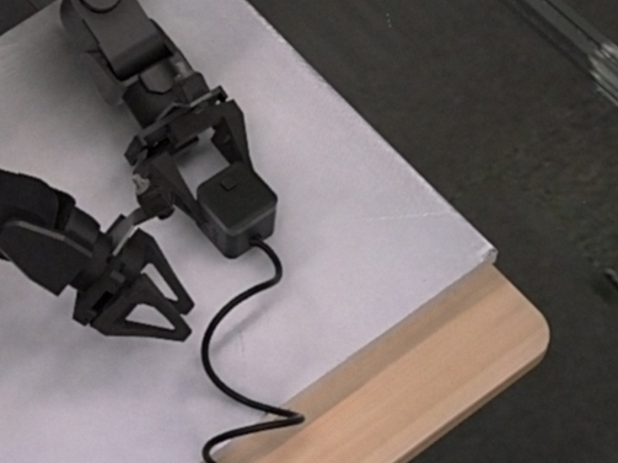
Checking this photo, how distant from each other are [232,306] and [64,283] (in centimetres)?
15.9

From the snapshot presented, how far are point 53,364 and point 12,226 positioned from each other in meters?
0.188

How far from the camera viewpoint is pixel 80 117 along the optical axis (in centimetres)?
237.7

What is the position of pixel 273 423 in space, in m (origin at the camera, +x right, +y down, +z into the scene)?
(-0.031, 0.168, 2.125)

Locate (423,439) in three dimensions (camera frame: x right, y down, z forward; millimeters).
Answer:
(105, 191, 2240)

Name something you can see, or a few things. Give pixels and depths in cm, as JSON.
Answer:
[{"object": "black cube power socket", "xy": [243, 203], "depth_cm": 227.0}]

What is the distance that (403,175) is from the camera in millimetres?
2366

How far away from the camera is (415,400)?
2260 mm

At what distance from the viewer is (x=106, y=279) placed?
2112 mm

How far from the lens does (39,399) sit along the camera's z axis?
7.265 ft

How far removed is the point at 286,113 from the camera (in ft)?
7.855

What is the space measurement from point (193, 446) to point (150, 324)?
0.397 ft

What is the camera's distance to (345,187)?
2.354 metres

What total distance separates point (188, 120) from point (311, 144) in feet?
0.489

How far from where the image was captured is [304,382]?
7.347ft

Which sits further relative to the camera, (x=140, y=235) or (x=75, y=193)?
(x=75, y=193)
